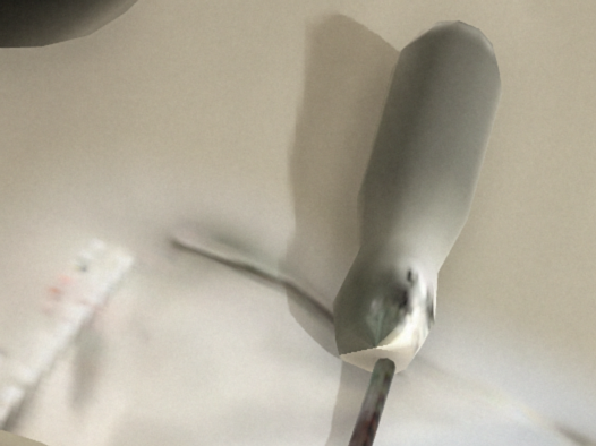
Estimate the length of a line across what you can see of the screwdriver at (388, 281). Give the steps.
Actual size ≈ 1.4 cm
Opposite edges: (349, 271), (436, 295)
Size in the image = √((436 - 349)² + (295 - 271)²) = 90 px
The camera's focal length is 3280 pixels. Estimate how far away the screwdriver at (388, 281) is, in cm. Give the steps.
Distance from the camera = focal length × actual size / size in the image = 3280 × 1.4 / 90 = 51.0 cm
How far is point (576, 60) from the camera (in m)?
0.587
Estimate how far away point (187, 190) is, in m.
0.510
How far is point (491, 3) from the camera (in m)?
0.586
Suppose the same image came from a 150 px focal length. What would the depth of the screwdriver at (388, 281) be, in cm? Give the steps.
Distance from the camera = focal length × actual size / size in the image = 150 × 1.4 / 90 = 2.3 cm
